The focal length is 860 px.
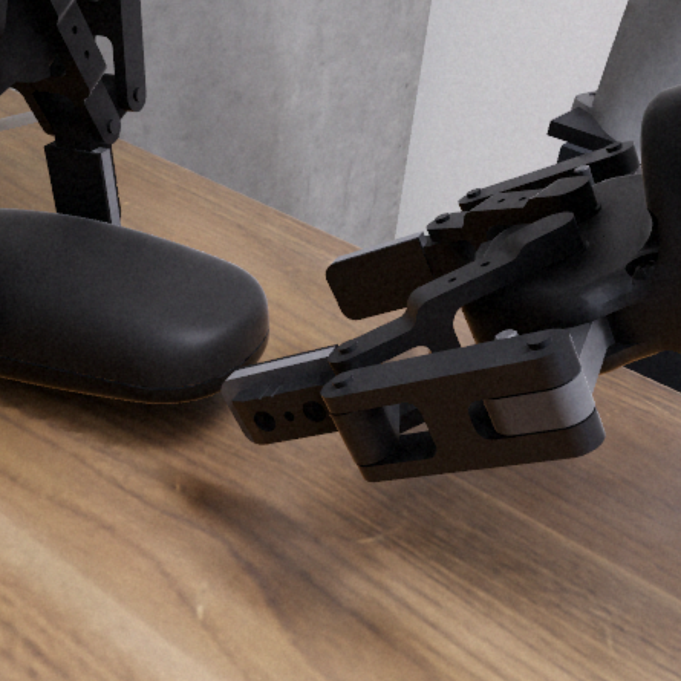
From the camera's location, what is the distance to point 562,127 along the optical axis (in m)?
0.572

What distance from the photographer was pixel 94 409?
0.947ft

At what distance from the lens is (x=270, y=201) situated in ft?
3.489

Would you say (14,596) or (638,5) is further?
(638,5)

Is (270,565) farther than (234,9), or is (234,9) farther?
(234,9)

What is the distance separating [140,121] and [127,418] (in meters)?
0.624

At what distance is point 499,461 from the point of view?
182 mm

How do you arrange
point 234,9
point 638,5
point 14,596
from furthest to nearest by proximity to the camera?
point 234,9 → point 638,5 → point 14,596

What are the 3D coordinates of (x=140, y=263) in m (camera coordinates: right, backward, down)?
(-0.063, -0.277, -0.024)

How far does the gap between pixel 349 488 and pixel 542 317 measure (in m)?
0.102

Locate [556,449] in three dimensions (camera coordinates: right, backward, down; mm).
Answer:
(44, -174, 22)

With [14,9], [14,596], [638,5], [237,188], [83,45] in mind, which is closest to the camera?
[14,596]

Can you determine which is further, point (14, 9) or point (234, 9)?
point (234, 9)

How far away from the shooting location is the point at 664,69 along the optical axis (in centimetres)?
52.6

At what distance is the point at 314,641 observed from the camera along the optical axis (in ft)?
0.721

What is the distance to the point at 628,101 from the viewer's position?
1.813 ft

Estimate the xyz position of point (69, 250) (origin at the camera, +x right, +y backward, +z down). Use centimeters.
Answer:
(-8.5, -27.8, -2.8)

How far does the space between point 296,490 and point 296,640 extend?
5.6cm

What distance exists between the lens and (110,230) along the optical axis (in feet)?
0.964

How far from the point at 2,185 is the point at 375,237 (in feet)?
3.004

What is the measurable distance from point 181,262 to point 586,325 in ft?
0.471

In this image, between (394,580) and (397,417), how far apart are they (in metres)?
0.058

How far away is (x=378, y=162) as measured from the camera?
4.021 ft
